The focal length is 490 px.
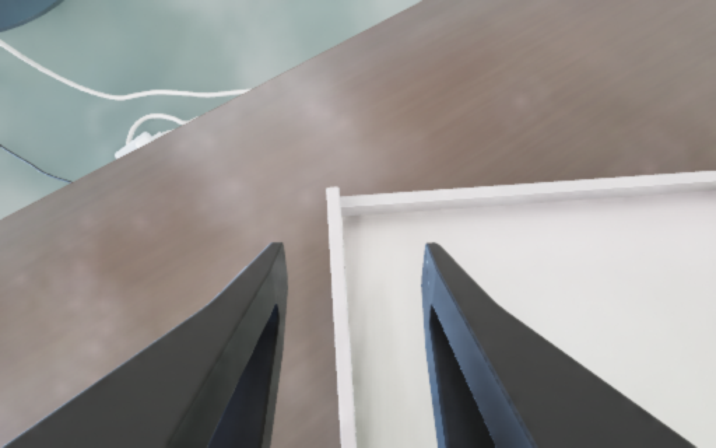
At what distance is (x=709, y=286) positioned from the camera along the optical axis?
0.167 metres

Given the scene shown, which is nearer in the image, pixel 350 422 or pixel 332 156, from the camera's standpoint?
pixel 350 422

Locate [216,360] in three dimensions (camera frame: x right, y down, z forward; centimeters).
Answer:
(-2.0, 1.9, 6.8)

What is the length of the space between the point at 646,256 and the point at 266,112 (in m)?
0.195

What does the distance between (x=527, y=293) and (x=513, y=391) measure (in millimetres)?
111

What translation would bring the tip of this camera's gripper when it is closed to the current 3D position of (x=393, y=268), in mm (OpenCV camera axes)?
(13, 6, 49)

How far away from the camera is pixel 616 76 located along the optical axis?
28.0 centimetres

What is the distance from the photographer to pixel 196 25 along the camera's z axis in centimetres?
122.4

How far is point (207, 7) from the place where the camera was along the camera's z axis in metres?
1.244

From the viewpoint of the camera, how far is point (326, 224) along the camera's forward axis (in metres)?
0.249

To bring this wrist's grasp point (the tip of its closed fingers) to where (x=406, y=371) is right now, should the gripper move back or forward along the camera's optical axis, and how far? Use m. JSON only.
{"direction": "forward", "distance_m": 0.037}

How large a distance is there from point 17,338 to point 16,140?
3.614ft

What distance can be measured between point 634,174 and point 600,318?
0.128 meters

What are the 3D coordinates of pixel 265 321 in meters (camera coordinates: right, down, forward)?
(-0.018, 0.019, 0.096)

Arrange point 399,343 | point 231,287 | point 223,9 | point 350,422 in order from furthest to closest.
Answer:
point 223,9, point 399,343, point 350,422, point 231,287

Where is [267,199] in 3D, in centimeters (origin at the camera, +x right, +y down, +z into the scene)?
(-4.6, -1.3, 25.4)

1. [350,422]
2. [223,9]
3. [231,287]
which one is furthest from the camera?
[223,9]

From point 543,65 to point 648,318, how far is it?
17.1 centimetres

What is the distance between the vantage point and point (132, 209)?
252 mm

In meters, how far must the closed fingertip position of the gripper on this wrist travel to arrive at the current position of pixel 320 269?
0.123

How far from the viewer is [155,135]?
42.04 inches

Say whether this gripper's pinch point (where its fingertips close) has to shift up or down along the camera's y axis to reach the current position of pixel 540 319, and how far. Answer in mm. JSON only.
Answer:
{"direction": "down", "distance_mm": 22}

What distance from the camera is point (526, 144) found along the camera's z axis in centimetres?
26.5

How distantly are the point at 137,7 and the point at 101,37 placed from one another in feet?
0.388

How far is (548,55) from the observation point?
285 mm

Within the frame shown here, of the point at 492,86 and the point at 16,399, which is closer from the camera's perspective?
the point at 16,399
